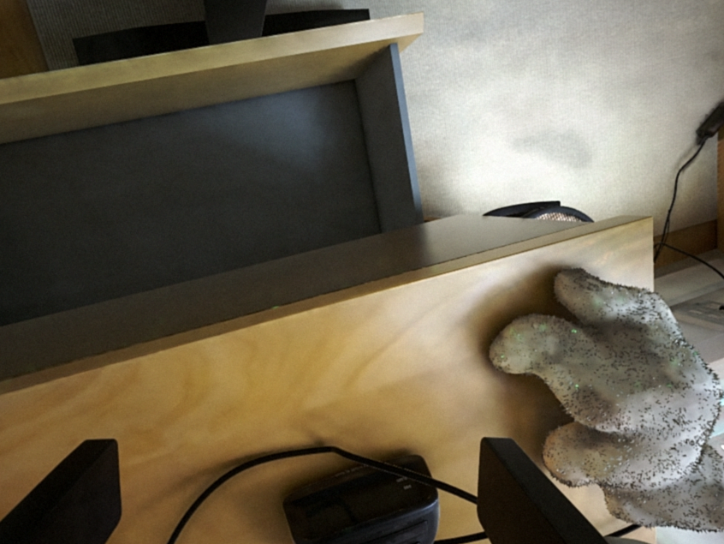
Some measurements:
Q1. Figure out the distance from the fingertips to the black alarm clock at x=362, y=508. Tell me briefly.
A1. Roughly 0.175 m.

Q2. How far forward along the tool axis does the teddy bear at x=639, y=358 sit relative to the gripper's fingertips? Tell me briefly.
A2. 0.112 m more.

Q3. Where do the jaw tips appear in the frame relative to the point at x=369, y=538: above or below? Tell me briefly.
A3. In the frame, the jaw tips are above the point at x=369, y=538.

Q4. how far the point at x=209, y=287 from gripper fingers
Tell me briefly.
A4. 0.314 m from the fingertips.

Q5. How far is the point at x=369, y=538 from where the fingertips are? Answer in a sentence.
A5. I'd put it at 0.173 m.

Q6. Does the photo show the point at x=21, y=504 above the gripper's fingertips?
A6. No.

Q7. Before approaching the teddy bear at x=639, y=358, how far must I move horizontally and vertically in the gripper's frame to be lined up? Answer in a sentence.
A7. Move the gripper 0.190 m right and 0.015 m down.

